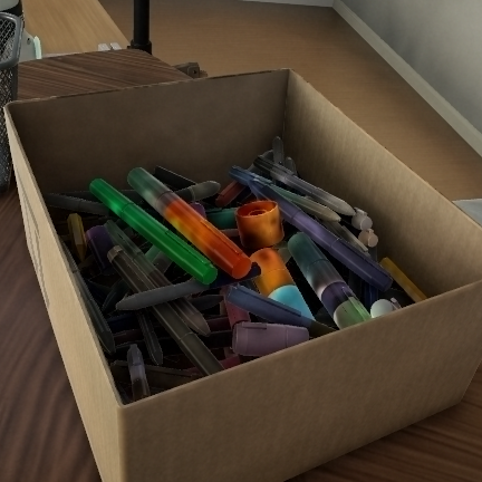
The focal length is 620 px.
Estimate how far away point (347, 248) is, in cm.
35.8
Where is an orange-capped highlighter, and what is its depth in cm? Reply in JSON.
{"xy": [154, 193], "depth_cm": 36.5}
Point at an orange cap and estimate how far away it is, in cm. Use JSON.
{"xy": [256, 219], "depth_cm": 35.1}
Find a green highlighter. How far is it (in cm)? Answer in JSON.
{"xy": [160, 240], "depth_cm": 33.2}
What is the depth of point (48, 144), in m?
0.39
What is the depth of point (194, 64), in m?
1.05
